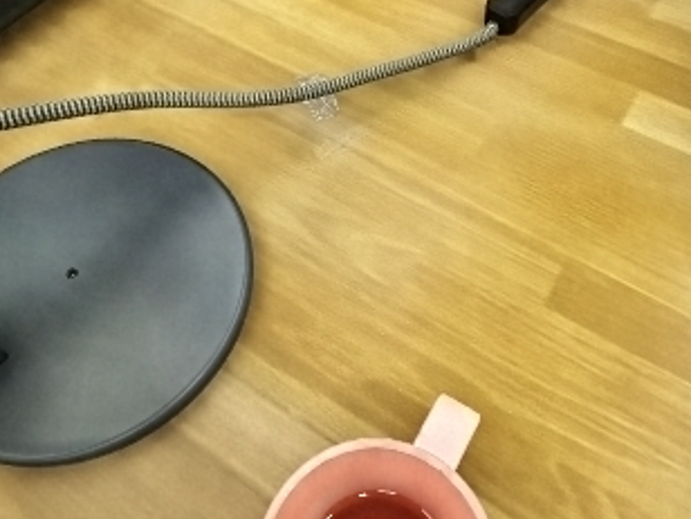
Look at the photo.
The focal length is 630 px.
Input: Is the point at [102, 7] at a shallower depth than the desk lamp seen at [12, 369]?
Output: no
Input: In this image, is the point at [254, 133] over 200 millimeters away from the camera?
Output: yes
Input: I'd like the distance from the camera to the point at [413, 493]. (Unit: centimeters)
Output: Its depth is about 20.9 centimeters.
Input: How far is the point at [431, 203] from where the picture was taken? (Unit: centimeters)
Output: 28.8 centimeters, roughly.
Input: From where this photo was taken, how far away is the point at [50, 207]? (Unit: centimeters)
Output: Depth: 28.4 centimeters.
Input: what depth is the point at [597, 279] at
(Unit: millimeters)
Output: I'd say 268 millimeters.
